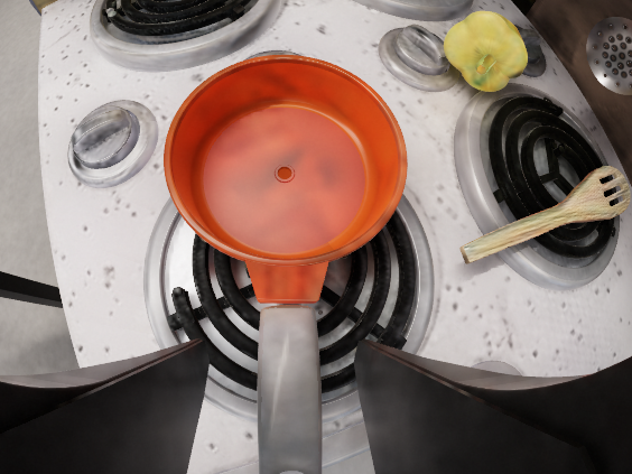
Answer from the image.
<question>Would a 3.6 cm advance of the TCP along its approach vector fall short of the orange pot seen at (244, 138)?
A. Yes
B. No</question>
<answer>A. Yes</answer>
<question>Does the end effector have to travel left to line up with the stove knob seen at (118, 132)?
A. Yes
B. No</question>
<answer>A. Yes</answer>
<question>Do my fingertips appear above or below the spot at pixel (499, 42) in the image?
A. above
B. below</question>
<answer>B. below</answer>
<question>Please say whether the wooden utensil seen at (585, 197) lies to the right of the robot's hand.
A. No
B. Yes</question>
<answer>B. Yes</answer>
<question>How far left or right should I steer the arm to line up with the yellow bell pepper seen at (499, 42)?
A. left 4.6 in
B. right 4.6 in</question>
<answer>B. right 4.6 in</answer>
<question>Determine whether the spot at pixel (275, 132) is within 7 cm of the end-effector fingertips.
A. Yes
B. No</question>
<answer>B. No</answer>
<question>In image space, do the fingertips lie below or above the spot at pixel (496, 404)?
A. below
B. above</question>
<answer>B. above</answer>
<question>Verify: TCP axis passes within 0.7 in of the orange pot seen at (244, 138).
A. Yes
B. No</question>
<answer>B. No</answer>
